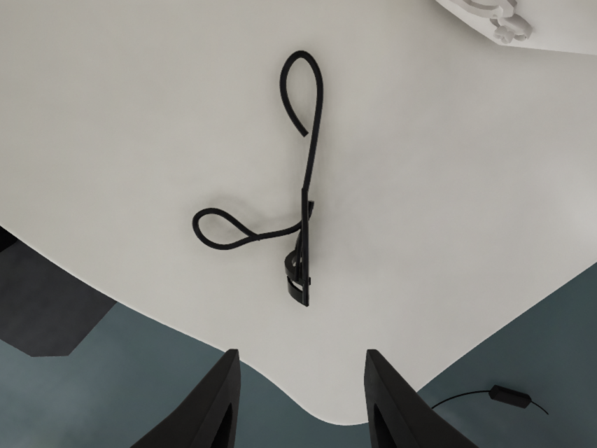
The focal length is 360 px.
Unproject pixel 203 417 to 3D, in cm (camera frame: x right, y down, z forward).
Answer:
(-2.0, 4.0, 7.5)

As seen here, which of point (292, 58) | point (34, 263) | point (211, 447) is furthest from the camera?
point (34, 263)

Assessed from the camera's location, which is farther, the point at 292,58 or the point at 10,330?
the point at 10,330

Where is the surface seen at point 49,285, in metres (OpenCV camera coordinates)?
(-0.538, 0.132, 0.789)

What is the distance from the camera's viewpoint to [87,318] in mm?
825

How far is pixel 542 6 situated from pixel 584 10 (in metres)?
0.013

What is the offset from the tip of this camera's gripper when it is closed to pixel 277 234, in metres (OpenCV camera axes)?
(-0.011, -0.039, 0.052)

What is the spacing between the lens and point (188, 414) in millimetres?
76

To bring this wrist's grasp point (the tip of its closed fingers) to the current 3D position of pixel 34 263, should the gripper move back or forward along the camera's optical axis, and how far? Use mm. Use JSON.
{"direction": "forward", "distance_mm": 653}

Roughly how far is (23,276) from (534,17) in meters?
0.957

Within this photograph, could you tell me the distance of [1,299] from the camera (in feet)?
2.636

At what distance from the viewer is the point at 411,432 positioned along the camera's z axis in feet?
0.231

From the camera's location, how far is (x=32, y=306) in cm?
81.1

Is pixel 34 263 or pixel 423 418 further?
pixel 34 263

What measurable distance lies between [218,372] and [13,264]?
0.888m

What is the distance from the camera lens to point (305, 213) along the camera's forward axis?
0.156m

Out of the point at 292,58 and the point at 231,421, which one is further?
the point at 292,58

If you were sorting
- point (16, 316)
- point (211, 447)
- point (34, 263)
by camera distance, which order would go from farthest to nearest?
point (16, 316) > point (34, 263) > point (211, 447)

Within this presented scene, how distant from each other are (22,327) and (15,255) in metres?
0.192

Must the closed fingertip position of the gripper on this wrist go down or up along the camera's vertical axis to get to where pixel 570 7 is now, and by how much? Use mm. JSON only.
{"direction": "up", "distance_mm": 92}

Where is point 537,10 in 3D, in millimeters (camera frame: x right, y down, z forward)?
(61, -54, 92)

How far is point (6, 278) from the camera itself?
0.782m

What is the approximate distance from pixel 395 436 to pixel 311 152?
0.363 ft

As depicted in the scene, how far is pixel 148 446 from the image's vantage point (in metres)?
0.066

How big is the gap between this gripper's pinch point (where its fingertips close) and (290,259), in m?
0.066

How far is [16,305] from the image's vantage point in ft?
2.657
